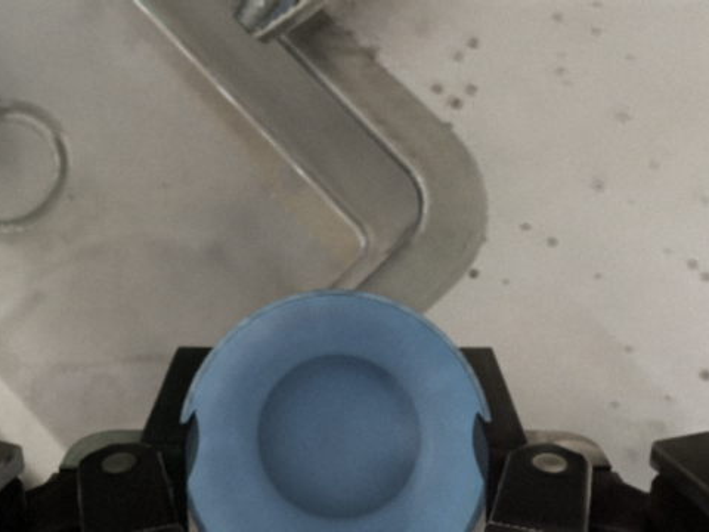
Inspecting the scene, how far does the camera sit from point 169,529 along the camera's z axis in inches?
4.07

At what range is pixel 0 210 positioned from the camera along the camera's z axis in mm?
298

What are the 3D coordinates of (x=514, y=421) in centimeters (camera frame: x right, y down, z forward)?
(2.4, 2.4, 13.9)

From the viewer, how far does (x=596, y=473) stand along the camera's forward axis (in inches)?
5.18

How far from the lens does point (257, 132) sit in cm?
30.4

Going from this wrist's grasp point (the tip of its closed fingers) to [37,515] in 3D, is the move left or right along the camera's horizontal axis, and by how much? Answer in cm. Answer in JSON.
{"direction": "left", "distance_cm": 3.9}

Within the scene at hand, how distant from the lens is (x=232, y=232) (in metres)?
0.299

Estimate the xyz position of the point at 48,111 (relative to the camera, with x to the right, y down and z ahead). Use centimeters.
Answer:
(-10.2, -5.1, 30.3)

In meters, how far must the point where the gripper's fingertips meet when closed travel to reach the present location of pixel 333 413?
0.032

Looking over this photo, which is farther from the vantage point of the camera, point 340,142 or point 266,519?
point 340,142

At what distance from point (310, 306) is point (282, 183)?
0.157m

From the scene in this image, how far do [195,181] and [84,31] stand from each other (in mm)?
64

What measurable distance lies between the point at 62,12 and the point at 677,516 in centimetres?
26.5

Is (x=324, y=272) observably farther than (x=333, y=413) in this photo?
Yes

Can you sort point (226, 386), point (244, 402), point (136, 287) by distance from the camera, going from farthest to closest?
1. point (136, 287)
2. point (244, 402)
3. point (226, 386)

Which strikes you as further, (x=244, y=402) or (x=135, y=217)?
(x=135, y=217)

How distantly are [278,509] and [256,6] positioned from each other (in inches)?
4.40

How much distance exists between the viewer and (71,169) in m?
0.300

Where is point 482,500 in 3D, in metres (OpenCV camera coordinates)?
(0.019, 0.035, 0.137)

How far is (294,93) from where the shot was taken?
259 millimetres

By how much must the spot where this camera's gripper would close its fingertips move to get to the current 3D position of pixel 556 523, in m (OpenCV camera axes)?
(0.028, 0.010, -0.061)

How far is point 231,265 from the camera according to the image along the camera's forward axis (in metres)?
0.297

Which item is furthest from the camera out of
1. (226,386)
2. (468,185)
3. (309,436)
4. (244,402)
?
(468,185)

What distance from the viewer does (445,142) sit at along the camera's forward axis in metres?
0.236

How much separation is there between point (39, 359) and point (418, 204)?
0.455ft

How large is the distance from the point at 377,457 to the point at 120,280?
5.12 inches

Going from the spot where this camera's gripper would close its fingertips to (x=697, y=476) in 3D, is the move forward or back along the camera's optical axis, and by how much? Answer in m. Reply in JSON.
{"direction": "back", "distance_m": 0.059}
